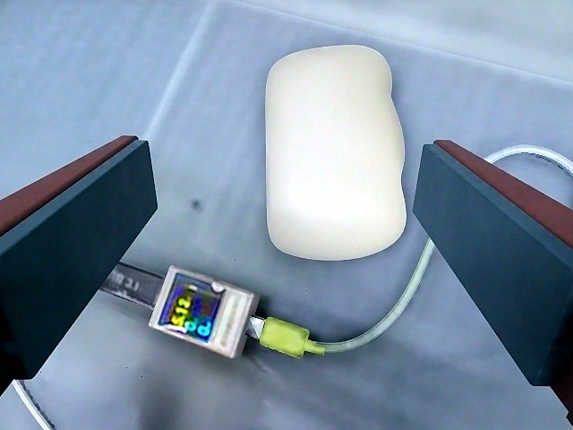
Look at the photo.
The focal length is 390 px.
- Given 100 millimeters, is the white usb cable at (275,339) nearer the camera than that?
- No.
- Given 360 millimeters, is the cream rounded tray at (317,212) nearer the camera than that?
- Yes.
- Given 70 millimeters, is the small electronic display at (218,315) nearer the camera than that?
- No.
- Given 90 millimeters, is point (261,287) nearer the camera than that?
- No.
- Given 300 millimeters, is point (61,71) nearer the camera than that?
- Yes.
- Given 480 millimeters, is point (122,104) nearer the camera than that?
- Yes.
